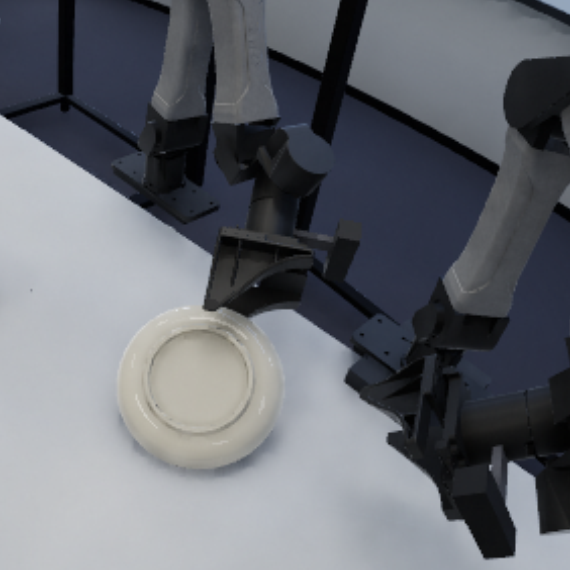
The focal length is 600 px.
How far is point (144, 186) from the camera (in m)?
0.899
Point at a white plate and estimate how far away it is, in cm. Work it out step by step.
Position in the image: (176, 378)
Edges: (117, 387), (284, 387)
Span in pixels = 284 − 117 = 167 px
Actual span ≈ 17.5 cm
Distance from the camera = focal length × actual span / span in pixels = 600 × 17.5 / 167 = 62.9 cm
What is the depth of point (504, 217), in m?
0.522
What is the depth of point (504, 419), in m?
0.448
